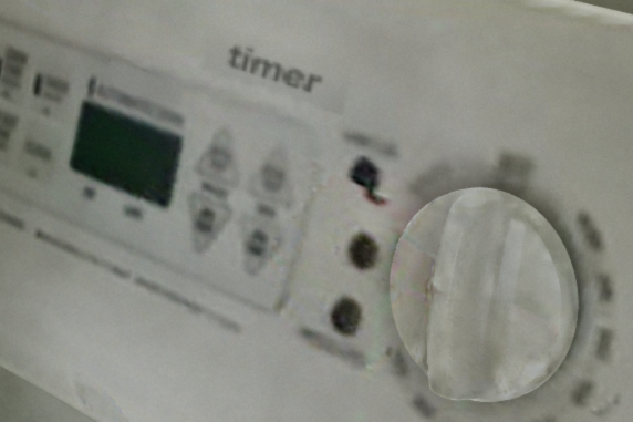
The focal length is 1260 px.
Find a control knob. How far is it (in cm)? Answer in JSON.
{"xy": [511, 329], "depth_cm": 29.1}
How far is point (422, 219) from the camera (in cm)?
30.4
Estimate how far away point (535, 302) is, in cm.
28.7
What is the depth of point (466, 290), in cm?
28.8
